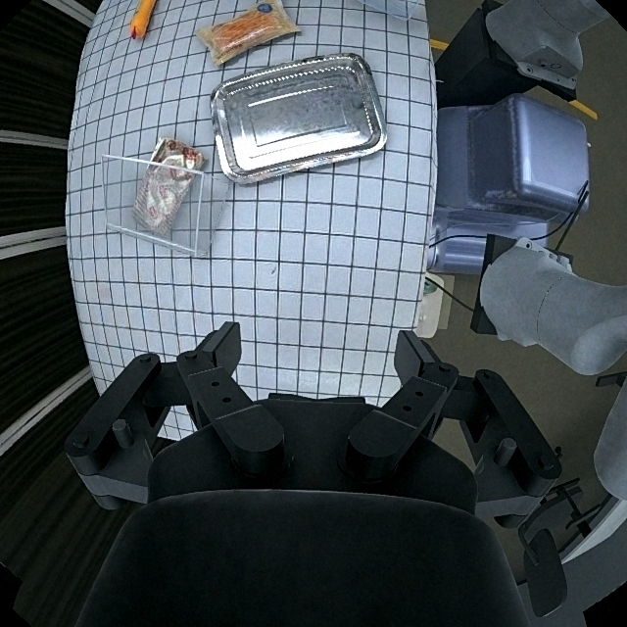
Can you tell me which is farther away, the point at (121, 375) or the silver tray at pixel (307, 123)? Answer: the silver tray at pixel (307, 123)
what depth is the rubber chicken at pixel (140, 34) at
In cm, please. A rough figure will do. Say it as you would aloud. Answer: thirty centimetres
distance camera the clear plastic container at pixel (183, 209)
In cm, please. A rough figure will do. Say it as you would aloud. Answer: thirty-six centimetres
